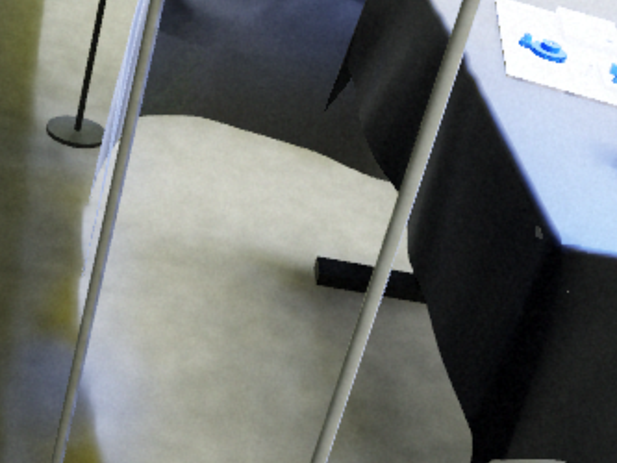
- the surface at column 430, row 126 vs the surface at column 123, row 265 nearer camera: The surface at column 430, row 126.
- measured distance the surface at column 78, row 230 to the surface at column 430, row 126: 1.7m.
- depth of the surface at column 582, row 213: 1.6m.
